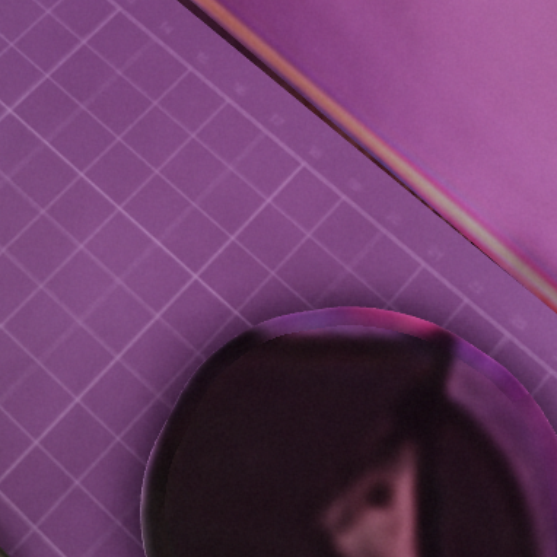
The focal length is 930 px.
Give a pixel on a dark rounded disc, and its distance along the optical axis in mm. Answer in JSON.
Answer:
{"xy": [289, 525], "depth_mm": 143}

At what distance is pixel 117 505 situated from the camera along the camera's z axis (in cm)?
16.6

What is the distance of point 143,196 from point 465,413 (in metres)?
0.073

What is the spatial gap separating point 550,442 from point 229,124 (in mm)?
84

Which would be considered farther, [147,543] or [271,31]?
[271,31]

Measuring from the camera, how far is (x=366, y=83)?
15.7cm

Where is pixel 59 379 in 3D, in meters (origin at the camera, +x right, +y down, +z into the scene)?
(-0.039, 0.018, 0.171)

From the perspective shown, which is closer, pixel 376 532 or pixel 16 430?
pixel 376 532

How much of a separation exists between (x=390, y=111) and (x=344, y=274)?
3.2 cm

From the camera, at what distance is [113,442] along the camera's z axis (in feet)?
0.551

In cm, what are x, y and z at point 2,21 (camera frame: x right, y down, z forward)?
(-5.5, -5.2, 18.8)

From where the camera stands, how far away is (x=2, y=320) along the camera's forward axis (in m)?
0.174

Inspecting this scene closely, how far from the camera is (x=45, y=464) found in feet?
0.550

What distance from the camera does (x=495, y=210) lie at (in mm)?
158

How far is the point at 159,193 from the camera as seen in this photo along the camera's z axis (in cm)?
17.8

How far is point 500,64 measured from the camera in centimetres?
12.2

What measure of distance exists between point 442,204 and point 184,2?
0.224ft
